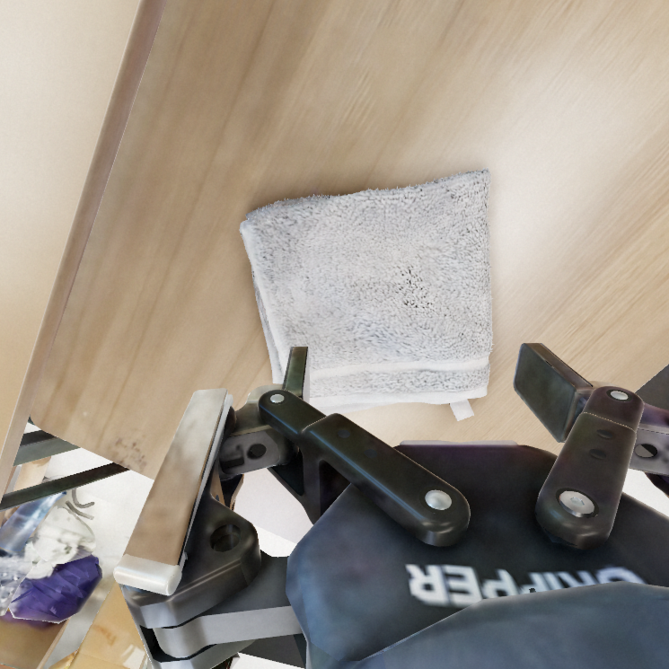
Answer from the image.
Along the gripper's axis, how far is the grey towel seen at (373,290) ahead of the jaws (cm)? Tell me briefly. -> 10.9cm.
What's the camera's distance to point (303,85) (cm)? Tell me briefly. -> I'd estimate 23.8cm.
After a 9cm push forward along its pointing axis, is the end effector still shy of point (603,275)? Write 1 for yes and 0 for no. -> 1
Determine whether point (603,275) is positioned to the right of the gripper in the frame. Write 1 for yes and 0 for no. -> 1
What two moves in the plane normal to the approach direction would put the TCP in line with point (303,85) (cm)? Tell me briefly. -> The move is 5.5cm left and 12.1cm up.
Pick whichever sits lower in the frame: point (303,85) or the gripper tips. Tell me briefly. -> The gripper tips are lower in the frame.
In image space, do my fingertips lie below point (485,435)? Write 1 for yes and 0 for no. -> 0.
